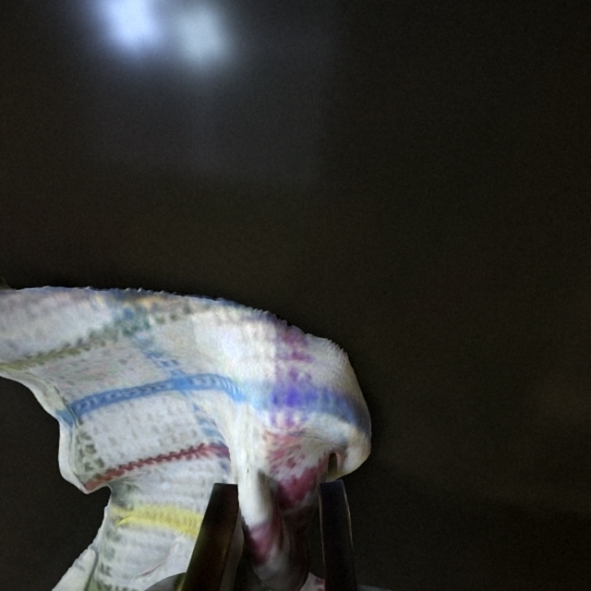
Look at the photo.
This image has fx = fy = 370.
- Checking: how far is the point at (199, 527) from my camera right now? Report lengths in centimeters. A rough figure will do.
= 13
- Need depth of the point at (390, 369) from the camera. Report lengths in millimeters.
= 111
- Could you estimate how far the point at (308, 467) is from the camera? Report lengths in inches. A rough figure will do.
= 4
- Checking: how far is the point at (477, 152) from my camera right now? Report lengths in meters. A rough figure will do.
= 0.09
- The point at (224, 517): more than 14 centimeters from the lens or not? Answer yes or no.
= No
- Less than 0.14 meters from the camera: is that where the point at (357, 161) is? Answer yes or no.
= Yes
